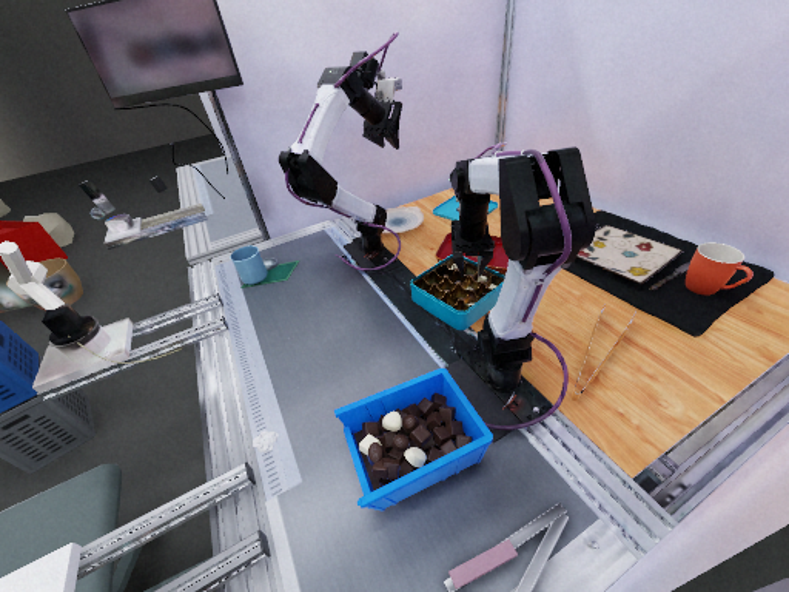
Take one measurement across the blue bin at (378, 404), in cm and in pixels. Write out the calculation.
Real size ≈ 21.0 cm
Edges: (352, 462), (476, 413)
Size in pixels = √((476 − 352)² + (462 − 413)²) = 133 px
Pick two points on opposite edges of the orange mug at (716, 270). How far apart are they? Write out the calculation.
Real size ≈ 10.8 cm
Edges: (708, 243), (722, 288)
Size in pixels = √((722 − 708)² + (288 − 243)²) = 47 px
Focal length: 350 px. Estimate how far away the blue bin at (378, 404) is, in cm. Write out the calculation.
Distance = focal length × real size / size in pixels = 350 × 21.0 / 133 = 55.3 cm
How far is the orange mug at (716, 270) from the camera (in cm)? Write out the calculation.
Distance = focal length × real size / size in pixels = 350 × 10.8 / 47 = 80.4 cm
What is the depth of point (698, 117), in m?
0.897
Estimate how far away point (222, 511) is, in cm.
57.5
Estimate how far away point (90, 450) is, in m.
1.553
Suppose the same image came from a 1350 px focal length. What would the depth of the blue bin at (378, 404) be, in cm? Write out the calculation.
Distance = focal length × real size / size in pixels = 1350 × 21.0 / 133 = 213.2 cm
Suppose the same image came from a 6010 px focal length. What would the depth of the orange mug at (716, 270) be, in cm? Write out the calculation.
Distance = focal length × real size / size in pixels = 6010 × 10.8 / 47 = 1381.0 cm
